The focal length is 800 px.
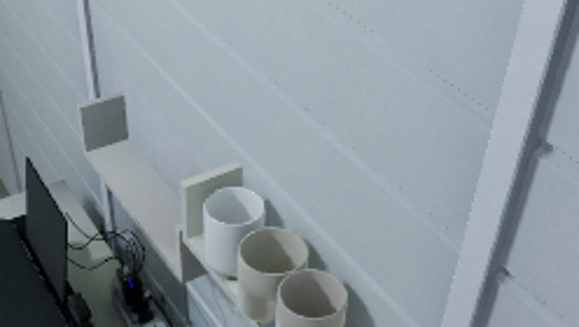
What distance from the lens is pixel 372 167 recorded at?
885 mm

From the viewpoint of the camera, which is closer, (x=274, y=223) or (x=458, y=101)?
(x=458, y=101)

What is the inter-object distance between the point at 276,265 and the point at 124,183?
47.5 centimetres

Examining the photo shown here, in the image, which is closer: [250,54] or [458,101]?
[458,101]

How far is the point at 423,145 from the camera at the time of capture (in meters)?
0.786

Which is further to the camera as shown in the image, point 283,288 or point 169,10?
point 169,10

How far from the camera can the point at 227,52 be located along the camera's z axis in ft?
3.562

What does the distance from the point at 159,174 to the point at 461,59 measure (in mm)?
871

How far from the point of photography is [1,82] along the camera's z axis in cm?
251.9

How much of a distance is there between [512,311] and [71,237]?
1252 mm

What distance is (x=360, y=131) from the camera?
87.1 cm

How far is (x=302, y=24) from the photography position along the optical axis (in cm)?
90.6

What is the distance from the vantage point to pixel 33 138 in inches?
93.77

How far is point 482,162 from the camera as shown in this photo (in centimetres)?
72.3

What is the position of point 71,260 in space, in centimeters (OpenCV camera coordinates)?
(-48.1, 21.3, 172.5)

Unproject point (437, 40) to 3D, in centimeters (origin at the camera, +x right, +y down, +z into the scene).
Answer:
(13.1, -10.9, 72.5)

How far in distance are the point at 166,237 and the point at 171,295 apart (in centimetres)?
34.2
